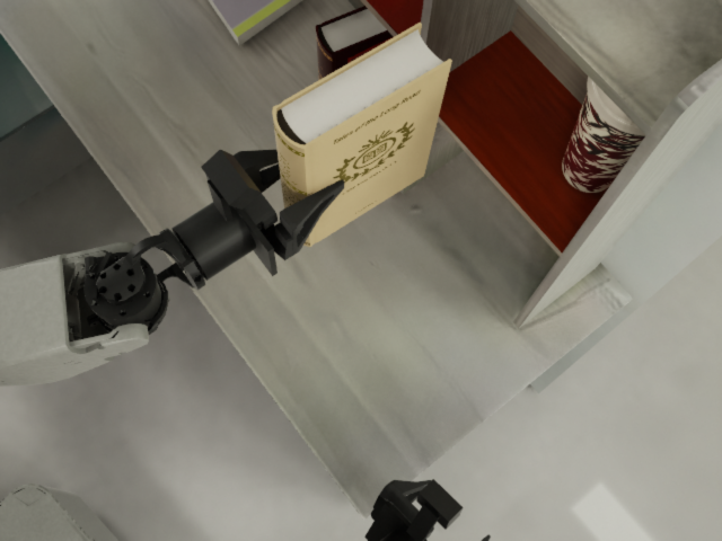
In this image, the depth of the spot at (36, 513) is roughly 59.1 inches.
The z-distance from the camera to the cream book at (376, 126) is 28.8 inches.
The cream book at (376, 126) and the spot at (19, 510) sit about 44.5 inches from each other.
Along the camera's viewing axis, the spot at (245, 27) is 50.4 inches out.
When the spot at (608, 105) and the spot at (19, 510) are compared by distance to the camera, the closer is the spot at (608, 105).
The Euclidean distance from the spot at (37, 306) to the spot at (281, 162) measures 9.7 inches.
